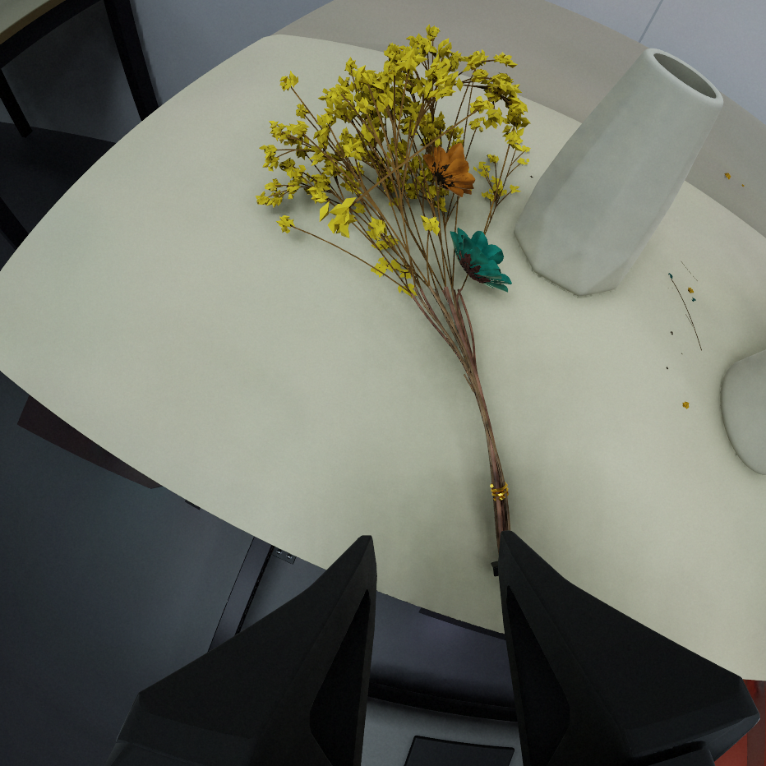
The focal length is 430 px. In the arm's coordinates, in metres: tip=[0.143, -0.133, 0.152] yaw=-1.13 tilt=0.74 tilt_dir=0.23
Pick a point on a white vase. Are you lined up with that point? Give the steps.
White vase: at (620, 159)
Where the gripper would land if lowered straight down: (405, 547)
Offset right in the image ≈ 0.086 m
Offset up in the image ≈ 0.152 m
Image right, in the arm's axes = (cos(yaw), sin(yaw)) = (cos(-1.13), sin(-1.13)) = (0.427, -0.904)
Image up, in the arm's axes = (-sin(yaw), cos(yaw)) = (0.904, 0.427)
Move = offset right * image right + offset up * image up = 0.086 * (0.427, -0.904) + 0.152 * (0.904, 0.427) = (0.174, -0.013) m
New position = tip + move = (0.143, -0.133) + (0.174, -0.013) = (0.317, -0.146) m
Length of the move = sqrt(0.174^2 + (-0.013)^2) = 0.174 m
Lined up (within 0.02 m)? 0.174 >= 0.02, so no
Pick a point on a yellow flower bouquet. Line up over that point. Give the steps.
Yellow flower bouquet: at (484, 260)
Where the gripper would land if lowered straight down: (405, 547)
Offset right in the image ≈ 0.030 m
Offset up in the image ≈ 0.118 m
Image right, in the arm's axes = (cos(yaw), sin(yaw)) = (cos(-1.13), sin(-1.13)) = (0.427, -0.904)
Image up, in the arm's axes = (-sin(yaw), cos(yaw)) = (0.904, 0.427)
Move = offset right * image right + offset up * image up = 0.030 * (0.427, -0.904) + 0.118 * (0.904, 0.427) = (0.119, 0.023) m
New position = tip + move = (0.143, -0.133) + (0.119, 0.023) = (0.262, -0.110) m
Length of the move = sqrt(0.119^2 + 0.023^2) = 0.121 m
Lined up before moving (within 0.02 m)? 0.121 >= 0.02, so no
